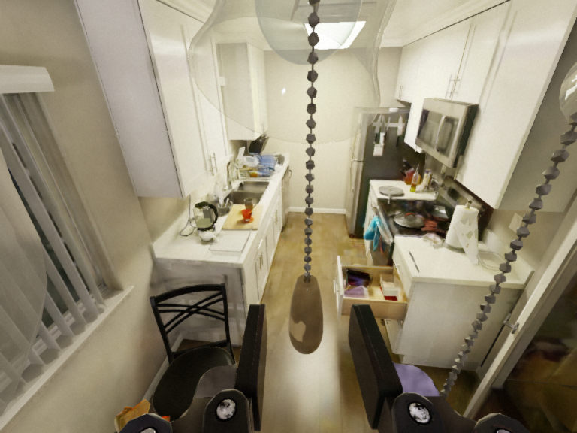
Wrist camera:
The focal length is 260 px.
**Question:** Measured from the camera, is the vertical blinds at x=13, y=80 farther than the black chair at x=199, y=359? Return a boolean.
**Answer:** false

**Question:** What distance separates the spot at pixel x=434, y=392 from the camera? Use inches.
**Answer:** 3.0 in

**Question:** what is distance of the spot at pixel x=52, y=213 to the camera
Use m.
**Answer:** 1.165 m

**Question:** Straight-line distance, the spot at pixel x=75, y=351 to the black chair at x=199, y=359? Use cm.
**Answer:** 63.7 cm

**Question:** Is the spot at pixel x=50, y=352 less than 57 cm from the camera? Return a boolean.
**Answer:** false

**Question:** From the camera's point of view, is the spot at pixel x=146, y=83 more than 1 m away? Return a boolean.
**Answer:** true

